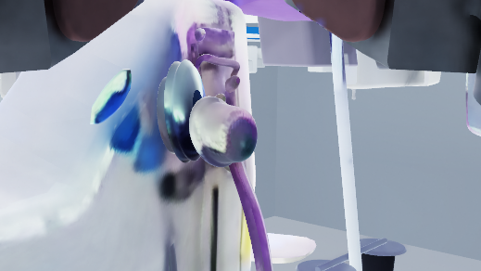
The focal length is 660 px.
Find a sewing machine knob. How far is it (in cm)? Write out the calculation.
Location: (214, 141)
Opposite edges: (189, 120), (255, 148)
Size in the image = sqrt((255 - 189)^2 + (148 - 120)^2) = 72 px
Real size ≈ 2.7 cm
Distance = focal length * real size / size in the image = 660 * 2.7 / 72 = 24.8 cm
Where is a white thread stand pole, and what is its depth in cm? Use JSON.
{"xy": [353, 225], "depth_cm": 103.1}
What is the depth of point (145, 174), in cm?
24.5
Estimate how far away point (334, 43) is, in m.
0.954
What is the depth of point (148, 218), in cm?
24.5
